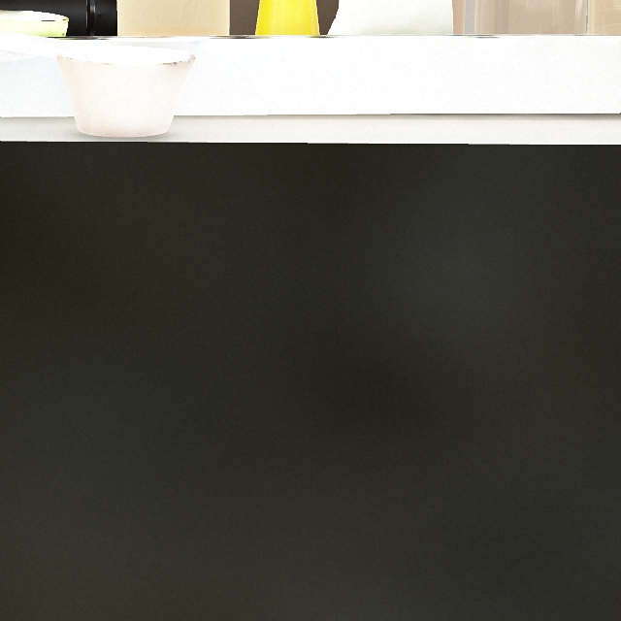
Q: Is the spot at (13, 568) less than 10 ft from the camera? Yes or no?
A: Yes
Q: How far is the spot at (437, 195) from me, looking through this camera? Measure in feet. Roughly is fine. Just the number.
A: 5
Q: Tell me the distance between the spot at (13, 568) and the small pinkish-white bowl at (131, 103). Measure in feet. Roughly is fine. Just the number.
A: 1
